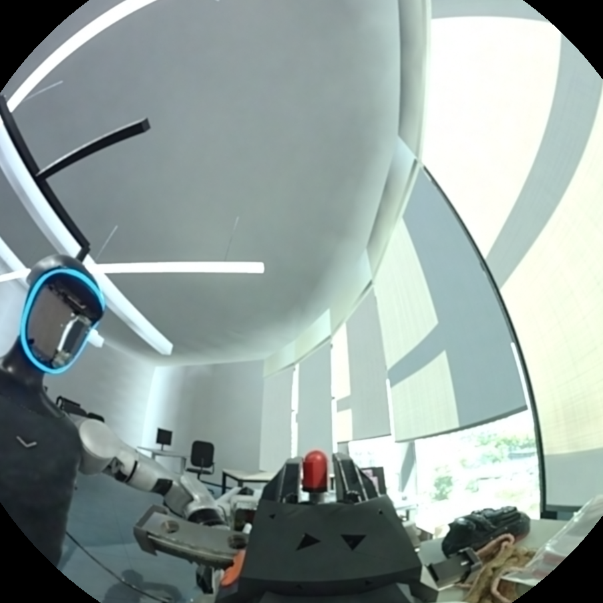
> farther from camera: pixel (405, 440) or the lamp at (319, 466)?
My answer is pixel (405, 440).
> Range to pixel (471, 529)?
It's 30.5 cm away.
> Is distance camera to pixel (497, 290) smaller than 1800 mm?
Yes.
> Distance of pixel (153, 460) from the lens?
Approximately 31.8 cm.
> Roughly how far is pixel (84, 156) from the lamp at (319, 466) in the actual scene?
103.9 cm
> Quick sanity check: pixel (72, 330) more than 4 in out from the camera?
Yes.
